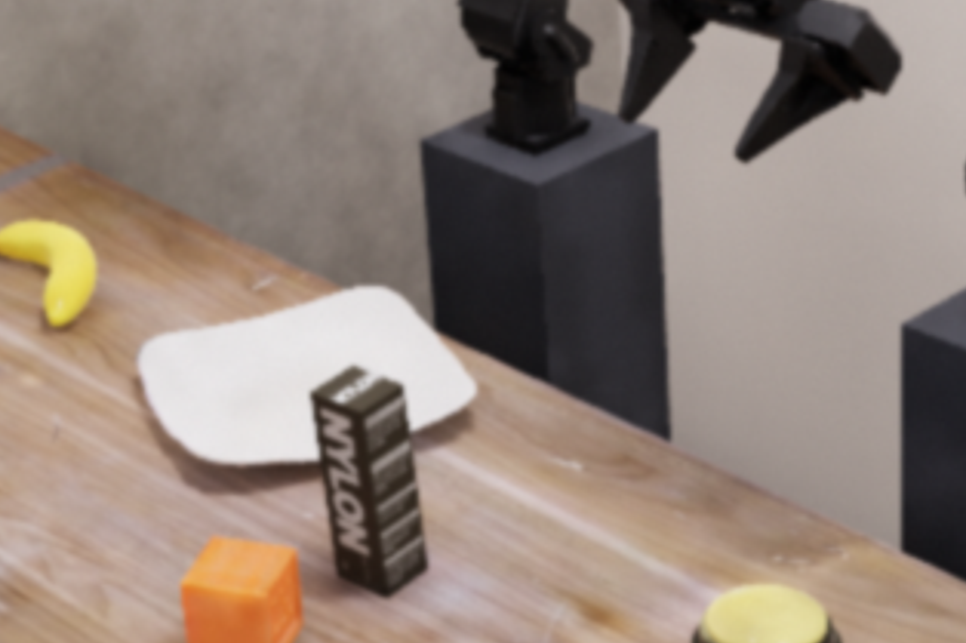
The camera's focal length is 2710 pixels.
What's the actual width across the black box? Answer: Somewhere near 0.06 metres.
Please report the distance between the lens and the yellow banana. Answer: It's 2.08 metres away.
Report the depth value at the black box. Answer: 1.63 metres, roughly.
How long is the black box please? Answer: I'd put the black box at 0.15 metres.
